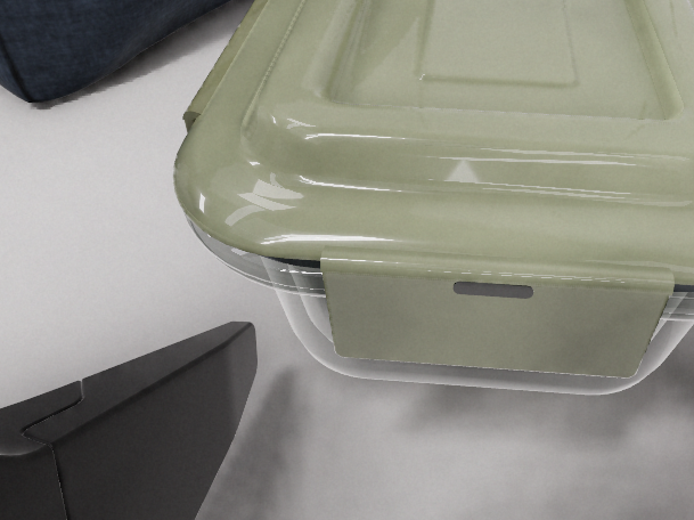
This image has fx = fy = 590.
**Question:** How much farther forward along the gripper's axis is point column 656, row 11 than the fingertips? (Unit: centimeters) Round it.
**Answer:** 2 cm or so.

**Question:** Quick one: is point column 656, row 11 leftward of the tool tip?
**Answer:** no

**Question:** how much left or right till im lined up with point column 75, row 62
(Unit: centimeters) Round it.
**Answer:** It comes to 13 cm to the left.

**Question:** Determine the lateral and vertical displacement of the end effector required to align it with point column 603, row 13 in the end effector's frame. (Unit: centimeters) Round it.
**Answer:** Translate 2 cm to the right and 6 cm up.

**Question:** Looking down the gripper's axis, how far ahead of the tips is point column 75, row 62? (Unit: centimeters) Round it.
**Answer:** About 10 cm.

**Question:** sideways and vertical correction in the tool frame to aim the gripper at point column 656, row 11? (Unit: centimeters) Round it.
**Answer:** Aligning the claw with point column 656, row 11 in the end effector's frame takes 3 cm to the right and 6 cm up.

